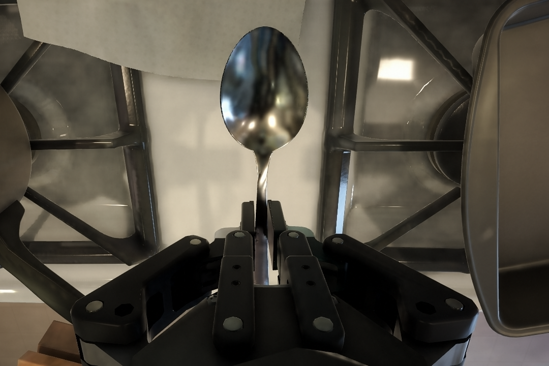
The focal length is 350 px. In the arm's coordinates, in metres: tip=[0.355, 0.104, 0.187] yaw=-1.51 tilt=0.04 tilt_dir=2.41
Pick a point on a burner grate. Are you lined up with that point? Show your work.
Burner grate: at (51, 251)
Going straight down, the gripper lands at: (258, 164)
Gap right in the image: about -0.186 m
Gap up in the image: about -0.085 m
Image right, in the arm's axes = (cos(yaw), sin(yaw)) = (cos(-1.51), sin(-1.51)) = (0.061, -0.998)
Image up, in the arm's axes = (-sin(yaw), cos(yaw)) = (0.998, 0.061)
Move = gap right * image right + gap up * image up = -0.186 * (0.061, -0.998) + (-0.085) * (0.998, 0.061) = (-0.096, 0.180) m
New position = tip + move = (0.355, 0.104) + (-0.096, 0.180) = (0.259, 0.284) m
Distance to move = sqrt((-0.096)^2 + 0.180^2) = 0.204 m
Lined up (within 0.02 m)? 0.204 >= 0.02, so no
